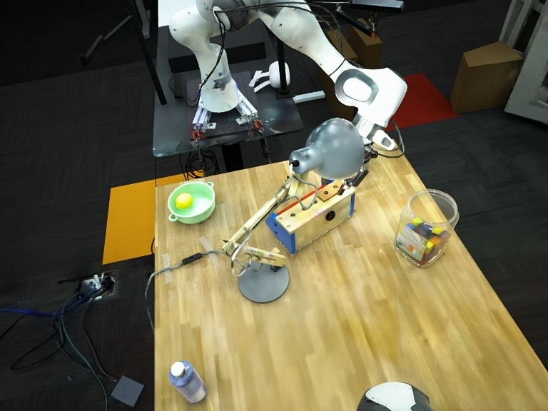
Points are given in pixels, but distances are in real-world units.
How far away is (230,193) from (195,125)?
0.38 meters

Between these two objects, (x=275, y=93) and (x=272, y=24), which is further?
(x=275, y=93)

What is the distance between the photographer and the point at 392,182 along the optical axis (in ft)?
4.31

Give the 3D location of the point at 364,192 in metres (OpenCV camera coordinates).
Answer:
(0.306, -0.044, 1.296)

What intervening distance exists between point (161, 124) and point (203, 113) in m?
0.20

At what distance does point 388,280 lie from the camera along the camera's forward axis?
107.2 centimetres

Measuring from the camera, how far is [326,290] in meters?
1.07

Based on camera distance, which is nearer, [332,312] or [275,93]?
[332,312]

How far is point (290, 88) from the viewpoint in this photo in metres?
1.74

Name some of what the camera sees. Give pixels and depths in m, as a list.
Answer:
- light green bowl [198, 208]: 1.307 m
- clear jar [427, 208]: 1.105 m
- headset [273, 68]: 1.741 m
- blue bottle [193, 391]: 0.848 m
- lamp [267, 280]: 1.096 m

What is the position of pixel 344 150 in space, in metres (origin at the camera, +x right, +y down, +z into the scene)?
(0.159, -0.125, 0.874)

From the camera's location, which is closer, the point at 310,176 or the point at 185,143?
the point at 310,176

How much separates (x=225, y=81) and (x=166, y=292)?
832mm

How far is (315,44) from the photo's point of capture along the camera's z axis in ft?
3.47

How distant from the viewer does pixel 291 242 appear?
109.4 cm

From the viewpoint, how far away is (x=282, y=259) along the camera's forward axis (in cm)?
106.4

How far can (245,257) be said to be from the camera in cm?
92.9

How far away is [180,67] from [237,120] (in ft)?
1.82
